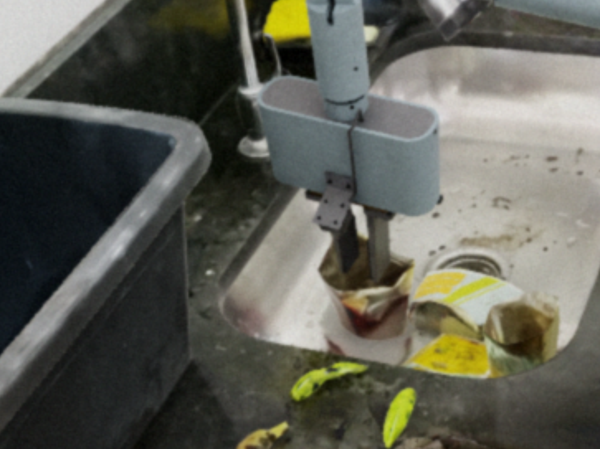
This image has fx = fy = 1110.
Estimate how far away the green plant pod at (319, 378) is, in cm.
92.5
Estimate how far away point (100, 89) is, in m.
1.044
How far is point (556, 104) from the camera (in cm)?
131.3
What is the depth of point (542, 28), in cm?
128.5
